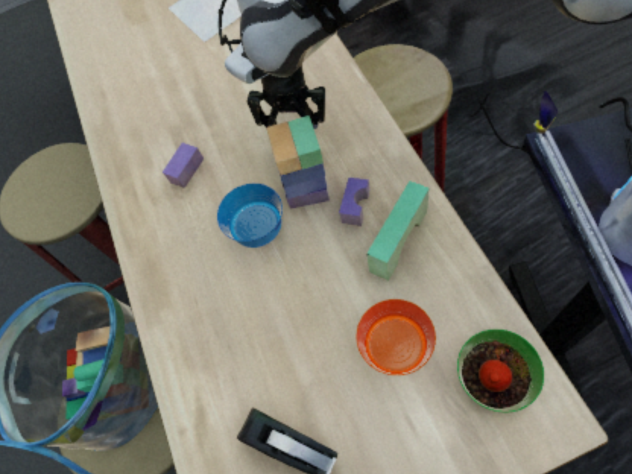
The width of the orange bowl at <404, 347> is 12.2 cm.
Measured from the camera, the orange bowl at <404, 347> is 80.3 cm away.
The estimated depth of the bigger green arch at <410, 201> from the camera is 83.0 cm.
